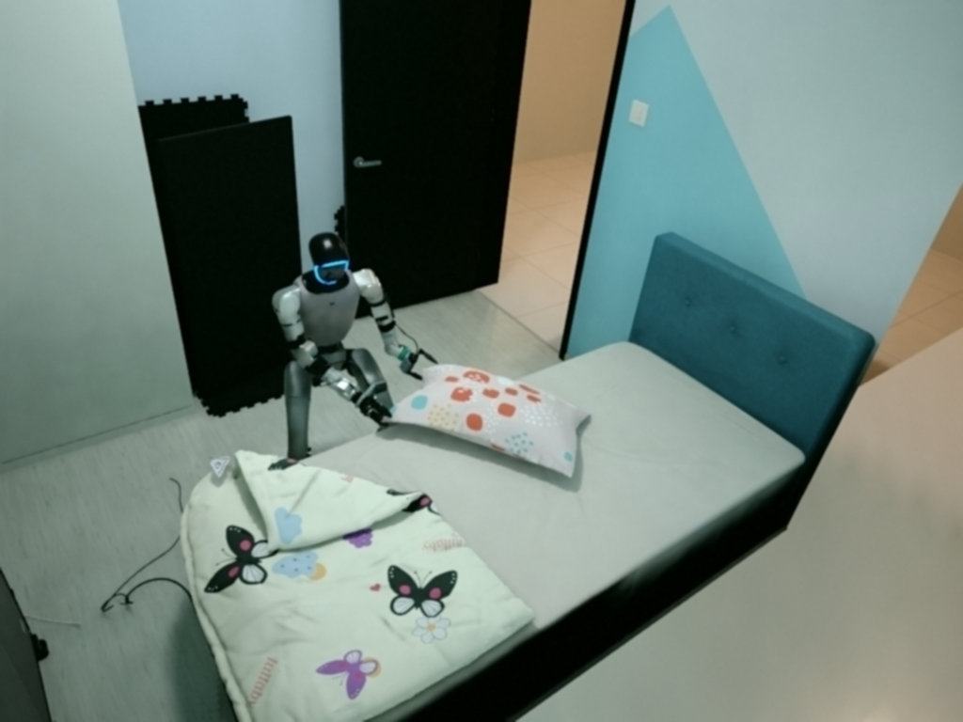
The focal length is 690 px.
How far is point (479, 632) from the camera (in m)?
1.69
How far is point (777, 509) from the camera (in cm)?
261.2
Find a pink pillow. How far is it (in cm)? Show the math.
Position in the image: (533, 421)
Edge pixels: (416, 392), (576, 438)
Apparent size = sqrt((576 - 416)^2 + (438 - 392)^2) = 166 px
Real size ≈ 56.5 cm
Distance from the camera = focal length * real size / apparent size = 690 * 56.5 / 166 = 234.8 cm
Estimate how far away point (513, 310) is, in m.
4.04
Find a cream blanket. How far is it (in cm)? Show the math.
Position in the image: (355, 601)
Edge pixels: (200, 623), (447, 524)
Apparent size = sqrt((447 - 200)^2 + (623 - 524)^2) = 266 px
Real size ≈ 69.3 cm
Distance from the camera = focal length * real size / apparent size = 690 * 69.3 / 266 = 179.8 cm
